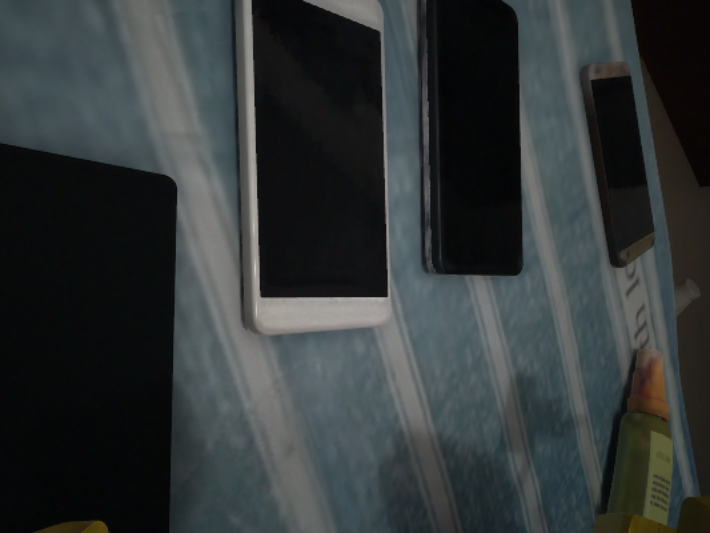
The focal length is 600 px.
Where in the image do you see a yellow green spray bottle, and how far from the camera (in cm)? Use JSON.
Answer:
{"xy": [653, 447], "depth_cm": 42.1}

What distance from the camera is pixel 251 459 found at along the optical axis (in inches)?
9.31

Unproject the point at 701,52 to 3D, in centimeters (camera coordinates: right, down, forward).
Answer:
(94.0, -58.0, 162.9)

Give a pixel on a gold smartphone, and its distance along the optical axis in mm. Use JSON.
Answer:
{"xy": [618, 201], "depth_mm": 445}

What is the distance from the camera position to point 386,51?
29.8 cm

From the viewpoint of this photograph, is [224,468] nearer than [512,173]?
Yes

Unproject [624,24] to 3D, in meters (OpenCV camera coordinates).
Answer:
(0.217, -0.195, 0.483)

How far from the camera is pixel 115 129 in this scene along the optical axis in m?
0.205

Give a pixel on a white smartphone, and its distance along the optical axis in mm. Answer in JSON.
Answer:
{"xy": [325, 256], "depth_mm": 254}

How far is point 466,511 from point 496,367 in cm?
8.1

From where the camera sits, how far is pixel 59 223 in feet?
0.606

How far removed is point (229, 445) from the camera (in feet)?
0.756

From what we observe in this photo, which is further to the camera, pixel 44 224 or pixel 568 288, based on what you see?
pixel 568 288

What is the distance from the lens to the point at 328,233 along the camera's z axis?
0.255m

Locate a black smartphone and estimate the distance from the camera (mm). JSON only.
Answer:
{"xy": [486, 84], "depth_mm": 332}

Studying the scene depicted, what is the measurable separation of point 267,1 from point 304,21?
0.061 feet

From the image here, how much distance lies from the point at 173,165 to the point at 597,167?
12.80 inches

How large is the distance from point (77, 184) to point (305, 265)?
0.299 feet

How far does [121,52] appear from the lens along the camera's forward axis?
20.8cm

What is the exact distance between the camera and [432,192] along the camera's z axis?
30.4cm

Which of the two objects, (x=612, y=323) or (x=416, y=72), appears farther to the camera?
(x=612, y=323)
